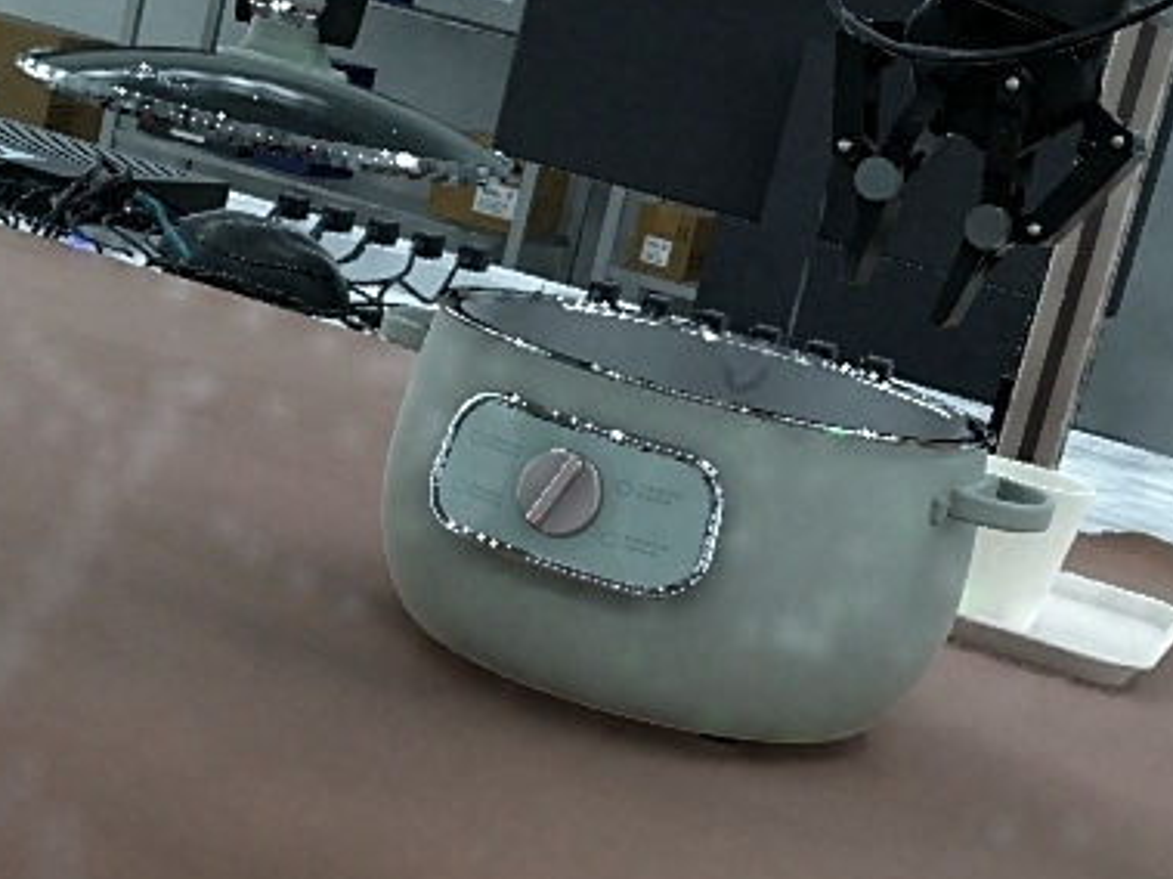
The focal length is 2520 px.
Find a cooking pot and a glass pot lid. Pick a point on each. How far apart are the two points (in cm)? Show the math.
Cooking pot: pixel (571, 459), depth ≈ 96.2 cm
Glass pot lid: pixel (292, 72), depth ≈ 113.6 cm
Gap across the image ≈ 22.1 cm
Depth gap = 113.6 − 96.2 = 17.4 cm
Distance = √(gap across the image² + depth gap²) = √(22.1² + 17.4²) = 28.1 cm
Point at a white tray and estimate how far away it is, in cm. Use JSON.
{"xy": [1087, 629], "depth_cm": 143.6}
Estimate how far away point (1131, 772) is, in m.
1.152
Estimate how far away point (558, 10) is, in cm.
231.4
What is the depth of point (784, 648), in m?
0.989
